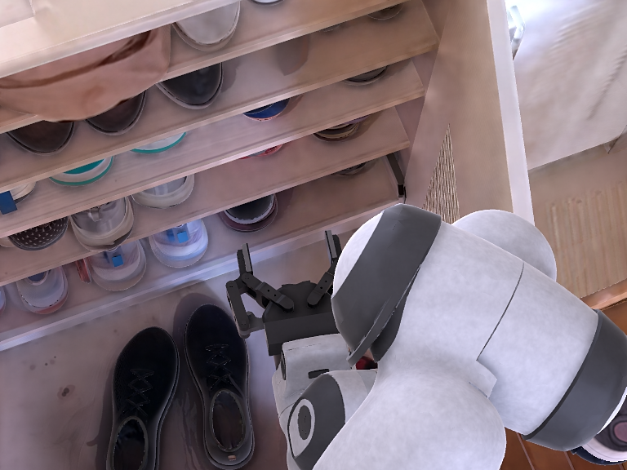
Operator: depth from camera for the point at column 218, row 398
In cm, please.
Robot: The camera is 223 centimeters from the point at column 218, row 398.
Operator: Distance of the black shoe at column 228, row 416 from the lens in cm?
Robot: Roughly 222 centimeters.
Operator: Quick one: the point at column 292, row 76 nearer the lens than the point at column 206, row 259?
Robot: yes
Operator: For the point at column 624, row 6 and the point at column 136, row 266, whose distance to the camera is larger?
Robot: The farther one is the point at column 136, row 266.
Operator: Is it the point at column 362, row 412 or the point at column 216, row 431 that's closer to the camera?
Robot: The point at column 362, row 412 sits closer.
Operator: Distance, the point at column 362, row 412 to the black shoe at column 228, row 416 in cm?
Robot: Around 128 centimeters.
